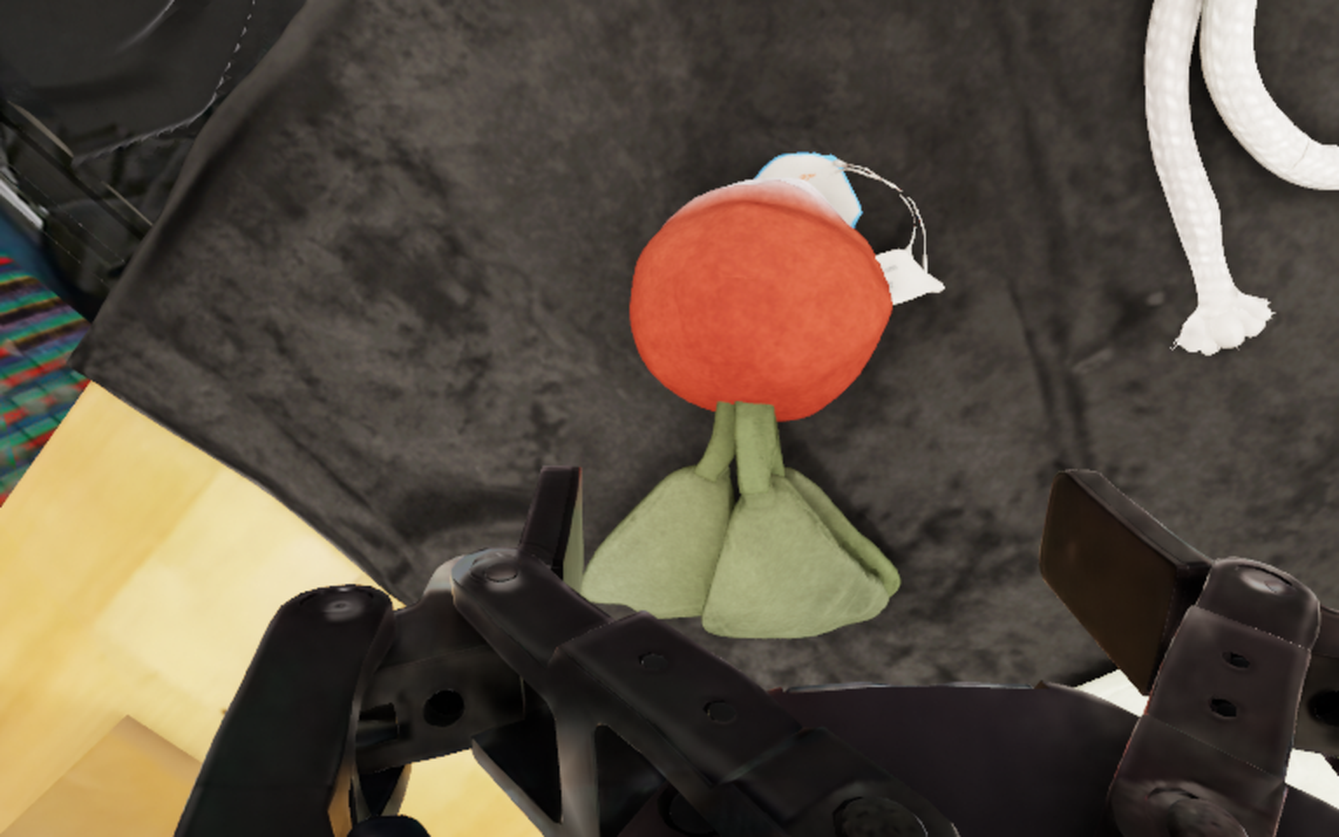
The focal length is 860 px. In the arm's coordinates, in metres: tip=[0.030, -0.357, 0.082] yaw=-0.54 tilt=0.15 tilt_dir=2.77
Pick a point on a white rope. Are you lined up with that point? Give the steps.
White rope: pixel (1165, 42)
Going straight down, the gripper lands at: (795, 348)
Gap right in the picture ≈ 0.112 m
Gap up in the picture ≈ 0.088 m
Picture right, in the arm's axes = (cos(yaw), sin(yaw)) = (cos(-0.54), sin(-0.54)) = (0.858, -0.514)
Picture up, in the arm's axes = (-sin(yaw), cos(yaw)) = (0.514, 0.858)
Move = gap right * picture right + gap up * picture up = 0.112 * (0.858, -0.514) + 0.088 * (0.514, 0.858) = (0.141, 0.018) m
Goal = tip + move = (0.030, -0.357) + (0.141, 0.018) = (0.171, -0.339) m
Length of the move = sqrt(0.141^2 + 0.018^2) = 0.142 m
Lined up (within 0.02 m)? 0.142 >= 0.02, so no
